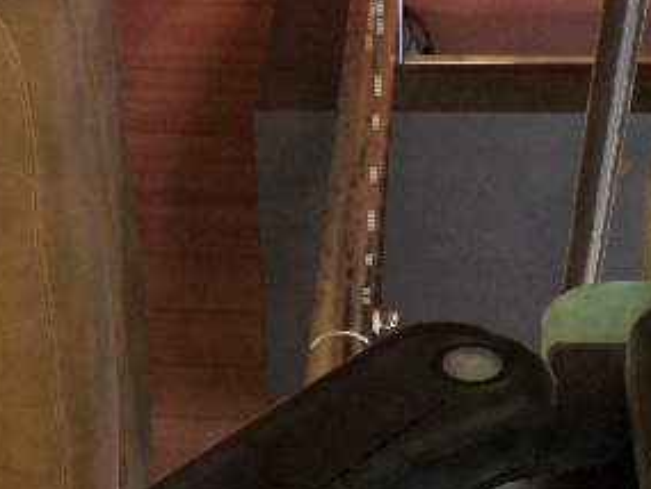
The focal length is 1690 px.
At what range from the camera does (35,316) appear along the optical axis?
0.954m

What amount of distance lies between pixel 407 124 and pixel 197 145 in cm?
54.2

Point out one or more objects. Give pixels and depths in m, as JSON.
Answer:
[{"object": "chrome clothes rack", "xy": [350, 291], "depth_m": 0.627}]

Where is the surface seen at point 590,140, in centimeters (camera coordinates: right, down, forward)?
(4.3, -1.7, 27.5)

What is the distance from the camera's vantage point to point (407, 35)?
124.8 centimetres

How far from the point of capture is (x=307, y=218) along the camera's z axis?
3.011 feet

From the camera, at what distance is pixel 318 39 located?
979mm

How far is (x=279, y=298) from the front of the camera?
3.096ft

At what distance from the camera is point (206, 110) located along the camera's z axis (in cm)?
139.2

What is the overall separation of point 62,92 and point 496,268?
25.4 cm

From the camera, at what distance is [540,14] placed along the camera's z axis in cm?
133.3

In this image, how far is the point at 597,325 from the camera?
0.138 m

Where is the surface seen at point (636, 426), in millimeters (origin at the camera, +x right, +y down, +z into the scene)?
(22, 13, 117)
